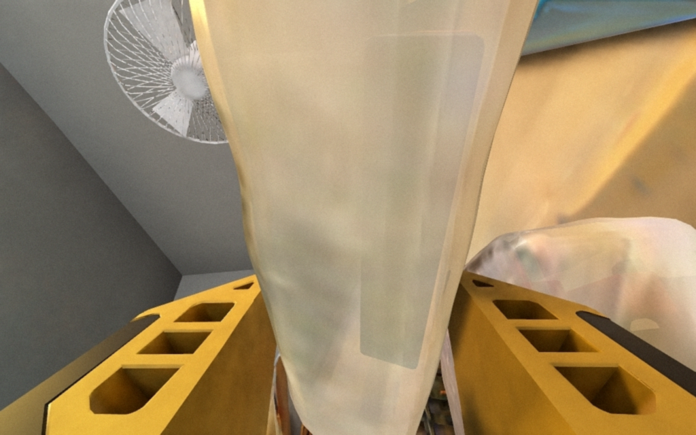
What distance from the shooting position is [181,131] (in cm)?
96.9

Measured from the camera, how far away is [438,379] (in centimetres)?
33.4

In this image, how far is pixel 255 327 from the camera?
7.3 centimetres

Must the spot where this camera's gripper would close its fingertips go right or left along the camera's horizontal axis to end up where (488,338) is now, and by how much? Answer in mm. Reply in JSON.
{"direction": "right", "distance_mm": 25}

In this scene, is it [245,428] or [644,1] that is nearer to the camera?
[245,428]

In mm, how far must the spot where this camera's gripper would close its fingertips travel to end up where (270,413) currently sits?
284

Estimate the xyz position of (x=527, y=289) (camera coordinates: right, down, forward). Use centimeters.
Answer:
(4.7, 1.9, 7.5)

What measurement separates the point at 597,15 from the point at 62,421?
231 millimetres

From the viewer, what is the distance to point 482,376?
0.213 ft

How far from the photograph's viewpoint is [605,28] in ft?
0.518

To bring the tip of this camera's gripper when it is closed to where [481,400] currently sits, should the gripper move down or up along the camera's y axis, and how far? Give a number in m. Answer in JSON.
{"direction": "down", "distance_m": 0.021}

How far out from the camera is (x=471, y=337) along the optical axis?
7.2cm

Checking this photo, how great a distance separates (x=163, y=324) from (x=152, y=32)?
0.997m

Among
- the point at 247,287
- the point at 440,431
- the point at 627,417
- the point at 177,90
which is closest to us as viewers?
the point at 627,417

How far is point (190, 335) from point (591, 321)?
0.277 feet

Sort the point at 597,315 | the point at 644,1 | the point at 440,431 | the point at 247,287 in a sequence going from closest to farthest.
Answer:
1. the point at 597,315
2. the point at 247,287
3. the point at 644,1
4. the point at 440,431

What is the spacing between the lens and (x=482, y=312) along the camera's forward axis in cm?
6.5

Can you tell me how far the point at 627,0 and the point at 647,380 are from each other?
0.518 feet

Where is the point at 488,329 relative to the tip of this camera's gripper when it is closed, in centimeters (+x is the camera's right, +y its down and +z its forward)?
(2.5, 0.3, -3.4)

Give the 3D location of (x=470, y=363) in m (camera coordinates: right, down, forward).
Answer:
(0.031, 0.037, 0.073)

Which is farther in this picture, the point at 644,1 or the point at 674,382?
the point at 644,1

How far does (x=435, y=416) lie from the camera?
0.997 ft

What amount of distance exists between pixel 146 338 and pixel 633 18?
0.231m

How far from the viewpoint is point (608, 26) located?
0.155 m

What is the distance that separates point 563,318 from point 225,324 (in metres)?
0.072

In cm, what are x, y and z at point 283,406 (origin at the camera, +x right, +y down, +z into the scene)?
(-6.4, 18.9, 29.0)

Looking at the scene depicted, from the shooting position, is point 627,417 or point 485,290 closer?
point 627,417
